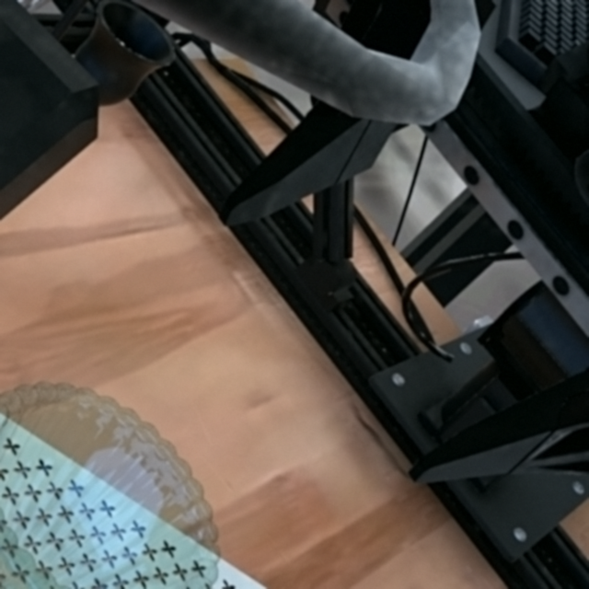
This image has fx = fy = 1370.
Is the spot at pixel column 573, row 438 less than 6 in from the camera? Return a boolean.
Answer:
false
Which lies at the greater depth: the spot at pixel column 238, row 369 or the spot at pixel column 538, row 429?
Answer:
spot at pixel column 238, row 369
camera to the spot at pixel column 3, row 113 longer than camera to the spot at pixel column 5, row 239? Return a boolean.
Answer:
false
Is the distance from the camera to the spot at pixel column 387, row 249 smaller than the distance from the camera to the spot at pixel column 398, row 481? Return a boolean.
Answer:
false
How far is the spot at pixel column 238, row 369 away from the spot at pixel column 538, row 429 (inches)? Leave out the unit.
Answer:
19.3
